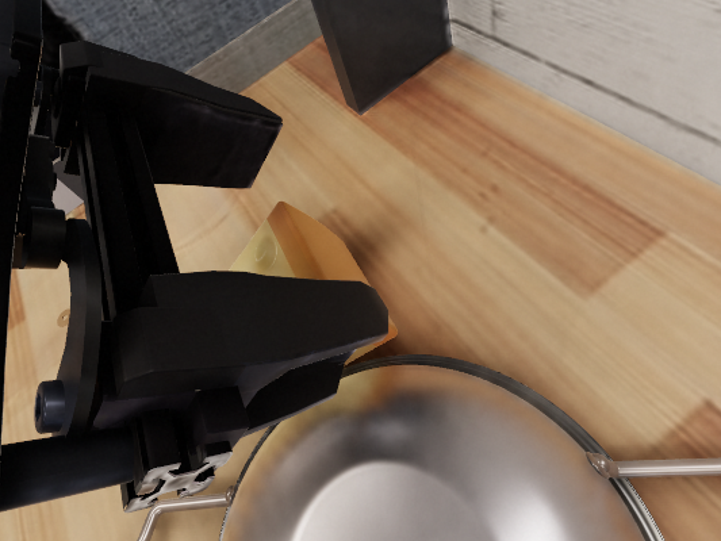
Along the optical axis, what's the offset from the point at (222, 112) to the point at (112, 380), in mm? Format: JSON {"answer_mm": -54}
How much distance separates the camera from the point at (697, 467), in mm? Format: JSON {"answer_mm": 113}
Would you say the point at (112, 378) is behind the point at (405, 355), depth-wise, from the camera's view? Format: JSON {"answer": false}
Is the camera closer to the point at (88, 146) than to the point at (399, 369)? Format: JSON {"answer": true}
